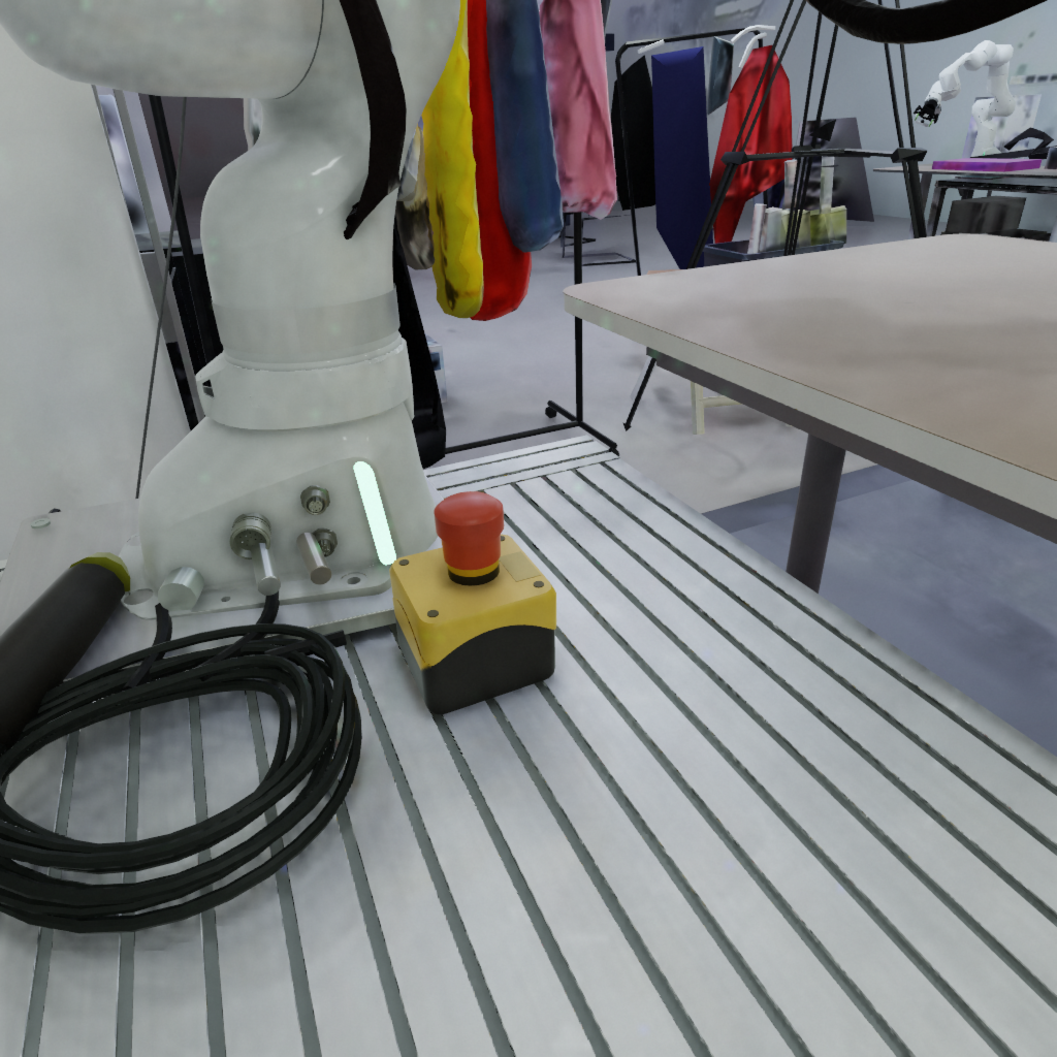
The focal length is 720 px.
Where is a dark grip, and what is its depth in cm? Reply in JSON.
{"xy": [46, 636], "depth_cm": 38.4}
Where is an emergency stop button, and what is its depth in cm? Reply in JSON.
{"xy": [461, 601], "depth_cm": 38.0}
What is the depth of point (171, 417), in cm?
152.0
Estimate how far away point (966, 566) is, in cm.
184.8
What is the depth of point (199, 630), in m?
0.42
